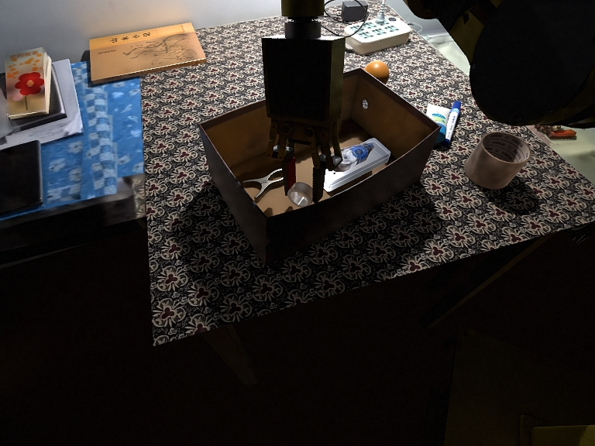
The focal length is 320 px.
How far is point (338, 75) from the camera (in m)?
0.38
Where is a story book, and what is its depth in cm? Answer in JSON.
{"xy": [24, 80], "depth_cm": 65.5}
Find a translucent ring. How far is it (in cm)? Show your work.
Location: (304, 191)
Edges: (287, 194), (312, 194)
Apparent span = 312 − 287 = 25 px
Actual span ≈ 3.9 cm
Depth = focal length × actual span / apparent span = 320 × 3.9 / 25 = 49.9 cm
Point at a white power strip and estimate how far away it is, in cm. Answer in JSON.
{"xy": [370, 30], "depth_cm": 79.6}
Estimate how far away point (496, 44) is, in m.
0.18
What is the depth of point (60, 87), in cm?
69.1
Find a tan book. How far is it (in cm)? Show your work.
Location: (173, 54)
Edges: (90, 62), (198, 41)
Apparent span = √((198 − 90)² + (62 − 41)²) = 110 px
Actual span ≈ 24.8 cm
Depth = focal length × actual span / apparent span = 320 × 24.8 / 110 = 72.1 cm
